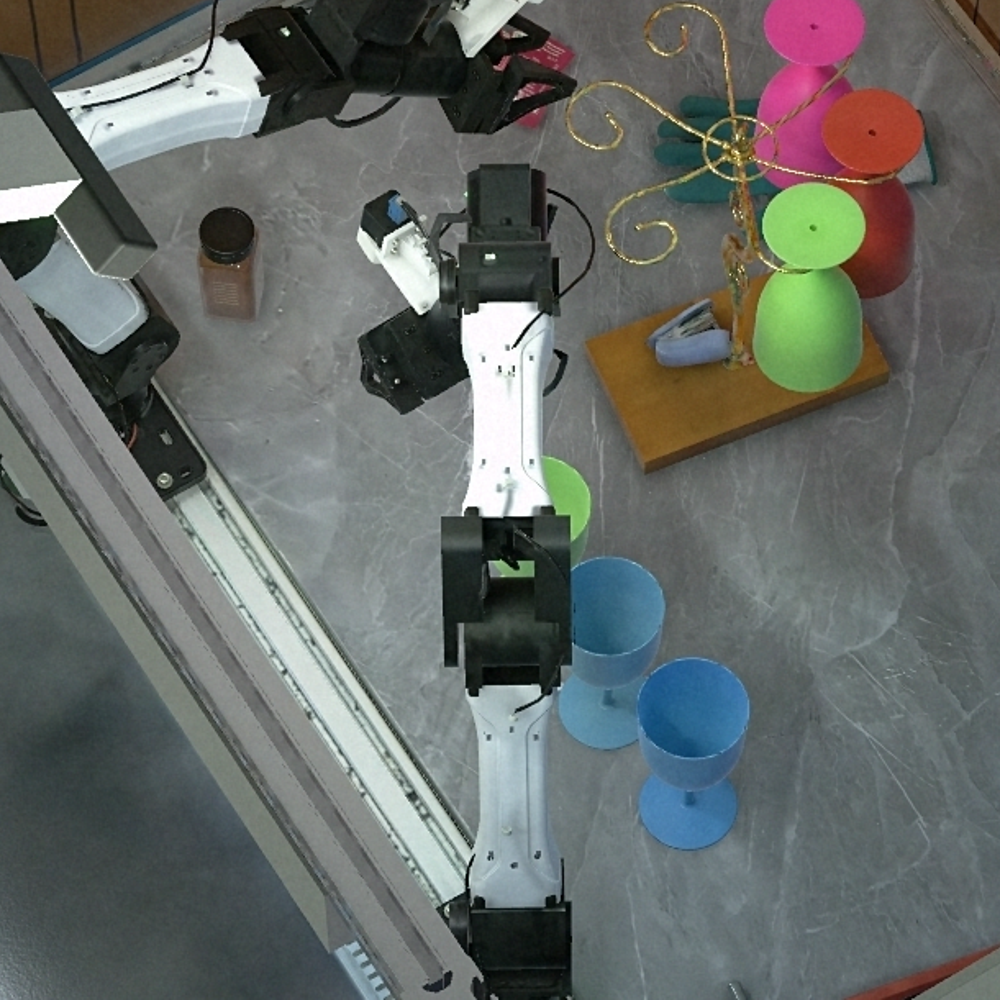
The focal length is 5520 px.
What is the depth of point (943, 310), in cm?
438.5
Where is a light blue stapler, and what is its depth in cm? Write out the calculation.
Position in the image: (676, 335)
Opposite edges: (657, 358), (719, 326)
Size in pixels = sqrt((719 - 657)**2 + (358 - 326)**2) = 70 px
Physical size ~ 5.6 cm
Depth = focal length * physical size / size in pixels = 5520 * 5.6 / 70 = 441.6 cm
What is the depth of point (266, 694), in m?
3.136
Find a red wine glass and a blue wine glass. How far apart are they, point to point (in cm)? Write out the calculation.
Red wine glass: at (866, 148), depth ~ 405.4 cm
Blue wine glass: at (697, 746), depth ~ 411.8 cm
Difference in the image plane ~ 46.0 cm
Depth difference = 411.8 - 405.4 = 6.4 cm
Total distance = sqrt(difference in the image plane**2 + depth difference**2) = sqrt(46.0**2 + 6.4**2) = 46.4 cm
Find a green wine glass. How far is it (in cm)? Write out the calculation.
Position in the image: (804, 327)
Opposite edges: (765, 285), (855, 288)
Size in pixels = sqrt((855 - 765)**2 + (288 - 285)**2) = 90 px
Physical size ~ 6.7 cm
Depth = focal length * physical size / size in pixels = 5520 * 6.7 / 90 = 410.9 cm
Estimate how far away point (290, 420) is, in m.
4.342
